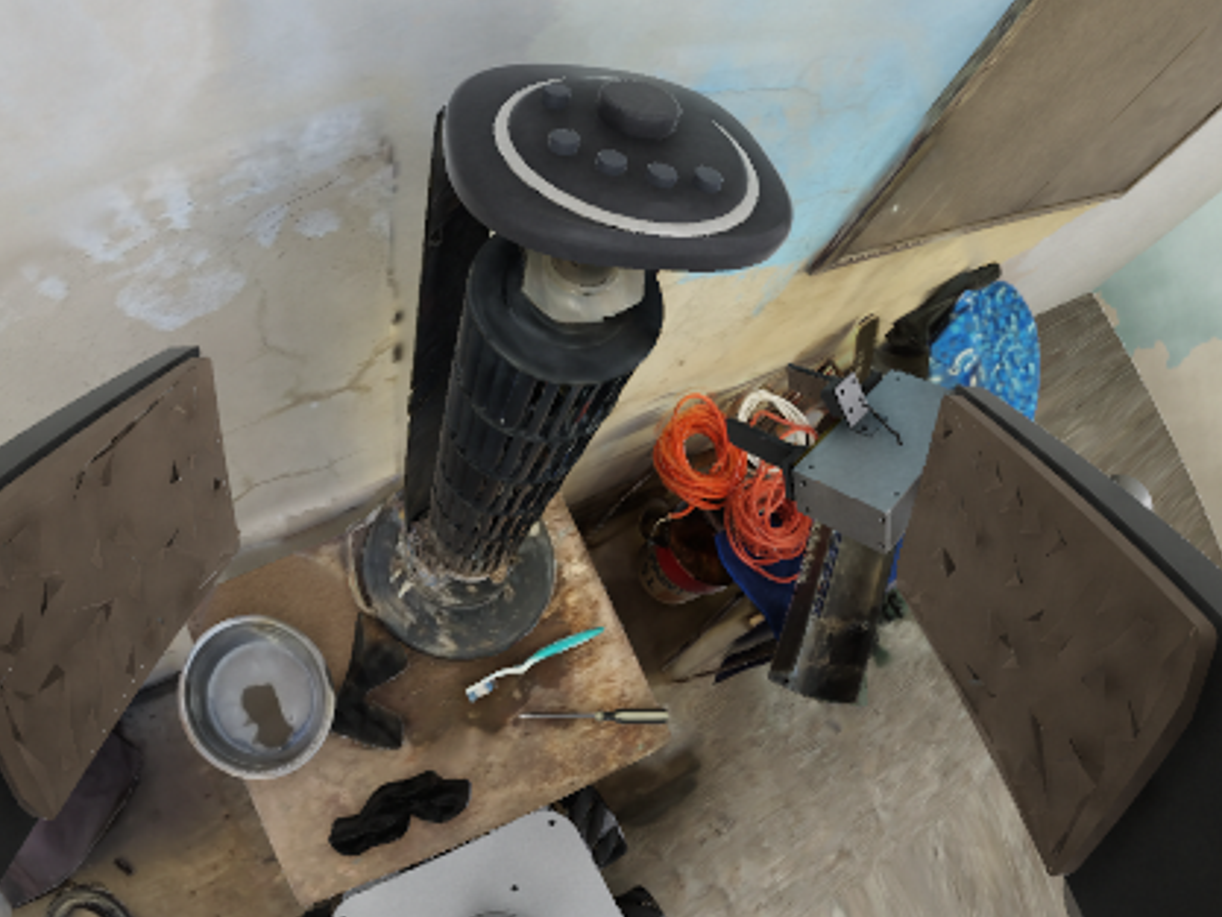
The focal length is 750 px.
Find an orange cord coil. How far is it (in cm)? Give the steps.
Location: (663, 464)
Edge pixels: (680, 399), (712, 509)
Size in pixels = √((712 − 680)² + (509 − 399)²) = 115 px
Physical size ≈ 18.1 cm
Distance = focal length × physical size / size in pixels = 750 × 18.1 / 115 = 118.0 cm
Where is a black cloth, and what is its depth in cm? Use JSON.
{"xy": [405, 804], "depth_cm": 81.3}
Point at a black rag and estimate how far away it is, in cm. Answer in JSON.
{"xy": [385, 651], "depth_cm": 85.3}
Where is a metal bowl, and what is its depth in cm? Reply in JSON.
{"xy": [227, 687], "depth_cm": 81.7}
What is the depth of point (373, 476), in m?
0.935
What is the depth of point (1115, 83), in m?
0.661
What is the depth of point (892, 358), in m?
1.312
